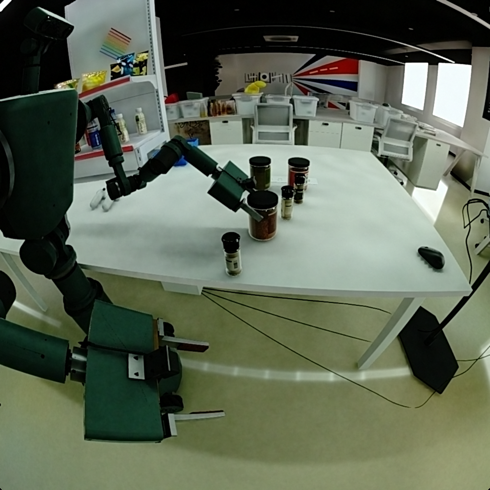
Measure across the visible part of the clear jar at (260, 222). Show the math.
Physical size ≈ 8.0 cm
Edges: (248, 222), (277, 222)
Apparent size = 277 - 248 = 29 px
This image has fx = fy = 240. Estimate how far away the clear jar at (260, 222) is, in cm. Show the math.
Depth = focal length * physical size / apparent size = 240 * 8.0 / 29 = 66.2 cm
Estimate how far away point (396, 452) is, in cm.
63.9
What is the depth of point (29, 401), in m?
0.792
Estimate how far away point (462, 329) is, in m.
1.064
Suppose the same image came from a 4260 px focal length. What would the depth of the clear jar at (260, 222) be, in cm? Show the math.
Depth = focal length * physical size / apparent size = 4260 * 8.0 / 29 = 1175.2 cm
